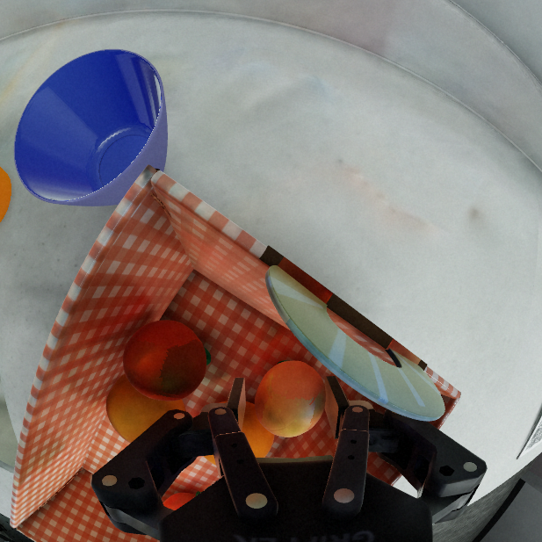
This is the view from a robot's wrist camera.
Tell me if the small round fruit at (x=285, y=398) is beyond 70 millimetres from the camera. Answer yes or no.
yes
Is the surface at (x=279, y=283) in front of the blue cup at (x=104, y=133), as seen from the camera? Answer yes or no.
yes
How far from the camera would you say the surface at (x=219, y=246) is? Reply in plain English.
From where the picture was taken, the surface at (x=219, y=246) is about 94 millimetres away.
